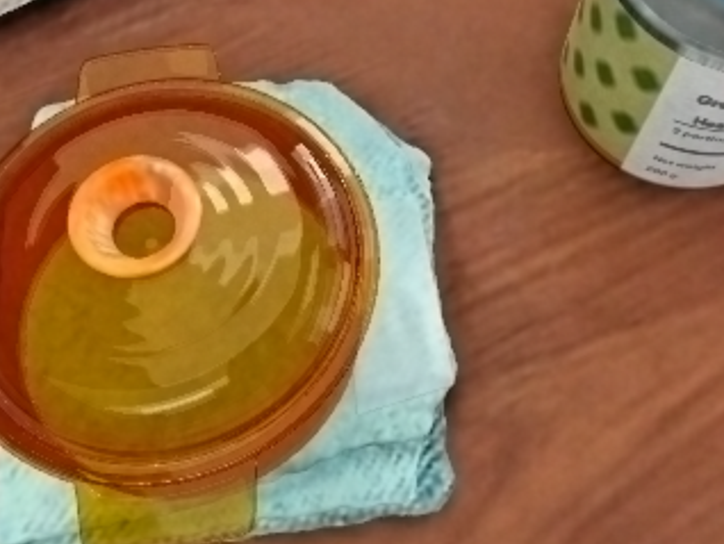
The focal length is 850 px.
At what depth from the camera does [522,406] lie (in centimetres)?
20.9

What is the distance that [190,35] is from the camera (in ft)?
0.819

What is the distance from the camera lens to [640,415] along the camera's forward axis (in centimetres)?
20.8

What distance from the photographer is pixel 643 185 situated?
23.0 cm

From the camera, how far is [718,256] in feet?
0.728

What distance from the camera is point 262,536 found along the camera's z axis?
7.85 inches

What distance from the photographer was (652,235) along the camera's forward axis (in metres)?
0.224

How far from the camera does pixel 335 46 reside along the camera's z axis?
248 millimetres
